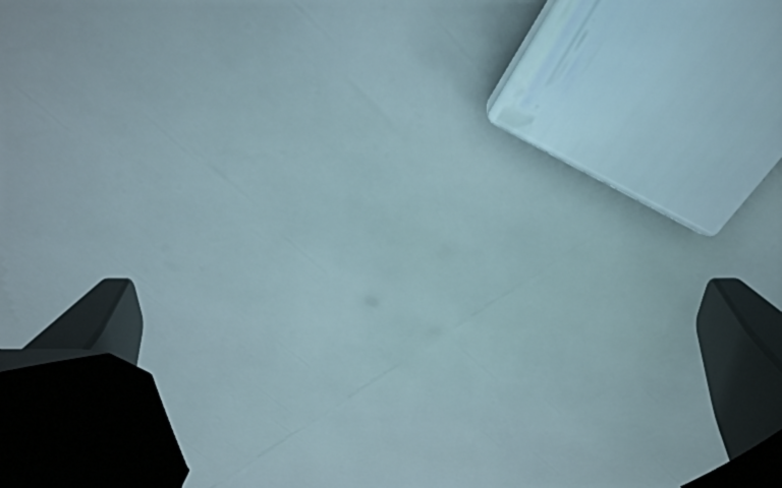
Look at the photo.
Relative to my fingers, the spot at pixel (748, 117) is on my right.
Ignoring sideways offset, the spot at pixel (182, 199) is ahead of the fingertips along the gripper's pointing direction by 8.5 cm.
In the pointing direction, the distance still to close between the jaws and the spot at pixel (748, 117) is 5.7 cm.
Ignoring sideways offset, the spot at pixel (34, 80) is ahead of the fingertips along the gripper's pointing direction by 9.0 cm.
